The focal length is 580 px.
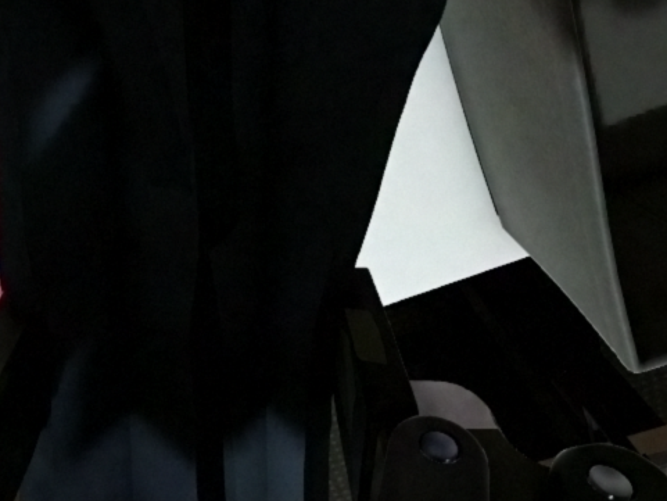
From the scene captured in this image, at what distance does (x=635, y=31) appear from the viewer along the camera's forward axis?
0.342 meters

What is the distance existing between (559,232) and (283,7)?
0.736ft

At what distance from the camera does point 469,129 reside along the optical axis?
355 mm

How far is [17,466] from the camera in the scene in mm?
94

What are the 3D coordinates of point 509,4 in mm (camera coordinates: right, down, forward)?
(67, -97, 229)

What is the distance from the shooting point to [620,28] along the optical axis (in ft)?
1.113

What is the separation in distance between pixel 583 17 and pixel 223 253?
1.002 ft

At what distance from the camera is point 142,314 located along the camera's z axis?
4.13 inches

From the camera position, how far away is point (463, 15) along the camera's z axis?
0.280m

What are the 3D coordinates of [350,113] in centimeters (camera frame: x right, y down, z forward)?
(0.2, -2.3, 9.6)

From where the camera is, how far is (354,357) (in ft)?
0.324

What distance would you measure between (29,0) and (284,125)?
0.153ft

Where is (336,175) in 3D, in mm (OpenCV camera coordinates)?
(0, -13, 100)

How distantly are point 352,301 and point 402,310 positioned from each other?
4.450 feet

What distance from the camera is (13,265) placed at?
0.093 metres

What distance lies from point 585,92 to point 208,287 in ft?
0.551

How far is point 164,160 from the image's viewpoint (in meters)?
0.093

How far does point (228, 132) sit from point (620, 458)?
0.069 meters
